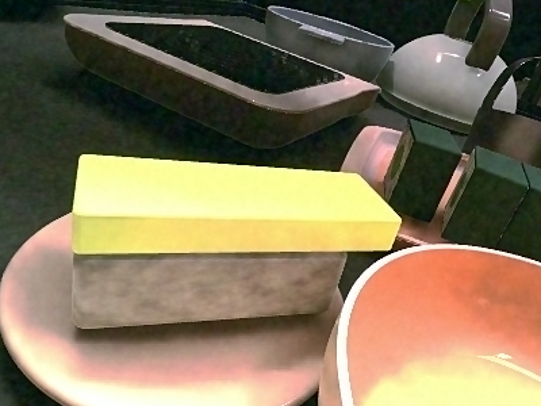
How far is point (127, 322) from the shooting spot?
0.103 metres

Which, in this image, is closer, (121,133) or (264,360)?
(264,360)

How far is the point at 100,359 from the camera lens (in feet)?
0.326

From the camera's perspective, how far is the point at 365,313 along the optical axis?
116 millimetres

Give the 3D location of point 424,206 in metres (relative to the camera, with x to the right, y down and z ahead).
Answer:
(0.070, 0.001, 0.201)

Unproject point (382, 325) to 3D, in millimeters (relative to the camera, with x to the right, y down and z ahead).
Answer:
(31, 34, 122)

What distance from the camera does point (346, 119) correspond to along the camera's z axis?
0.334m

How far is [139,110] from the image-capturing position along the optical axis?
24.6 cm

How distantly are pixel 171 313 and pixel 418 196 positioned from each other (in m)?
0.133

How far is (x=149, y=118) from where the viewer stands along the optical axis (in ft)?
0.785

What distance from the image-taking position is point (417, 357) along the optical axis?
0.125 m

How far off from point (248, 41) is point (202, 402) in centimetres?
27.3

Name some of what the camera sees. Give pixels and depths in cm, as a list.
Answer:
- toy tabletop cooker (233, 92): 20.2 cm
- steel biscuit cutter (528, 137): 26.4 cm

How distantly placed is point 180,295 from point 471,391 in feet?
0.272

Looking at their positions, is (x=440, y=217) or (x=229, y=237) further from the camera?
(x=440, y=217)

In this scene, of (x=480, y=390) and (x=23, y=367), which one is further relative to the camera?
(x=480, y=390)

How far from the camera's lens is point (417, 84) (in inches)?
15.10

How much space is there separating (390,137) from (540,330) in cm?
17.6
